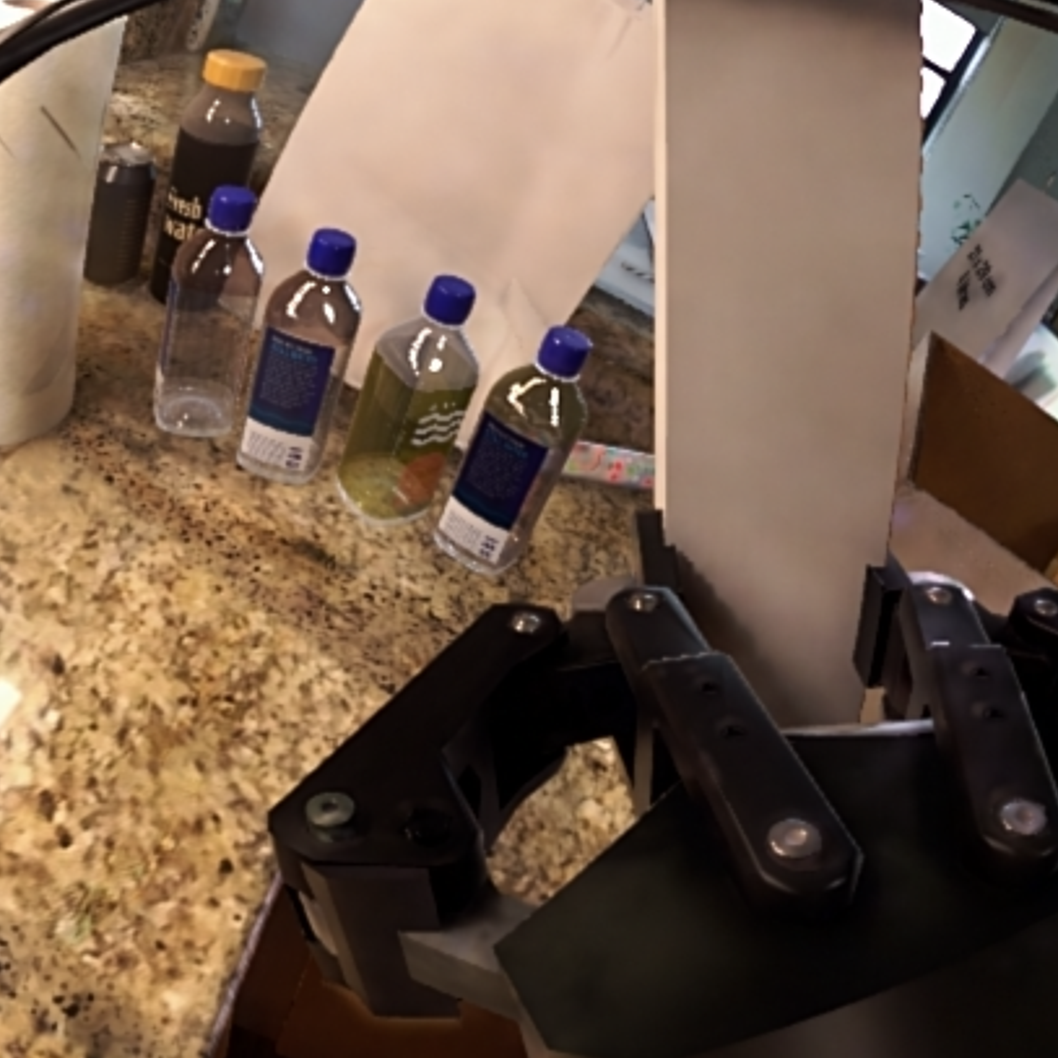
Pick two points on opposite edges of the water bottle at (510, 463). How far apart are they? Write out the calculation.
True size ~ 6.1 cm
Edge pixels: (468, 443), (553, 485)
Size in pixels = sqrt((553 - 468)**2 + (485 - 443)**2) = 95 px
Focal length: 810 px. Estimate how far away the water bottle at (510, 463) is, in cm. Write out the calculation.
Distance from the camera = focal length * true size / size in pixels = 810 * 6.1 / 95 = 52.0 cm
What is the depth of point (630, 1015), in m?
0.061
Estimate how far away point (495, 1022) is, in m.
0.571
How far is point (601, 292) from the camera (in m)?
0.759
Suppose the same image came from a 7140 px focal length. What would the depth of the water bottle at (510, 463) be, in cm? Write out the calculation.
Distance from the camera = focal length * true size / size in pixels = 7140 * 6.1 / 95 = 458.5 cm
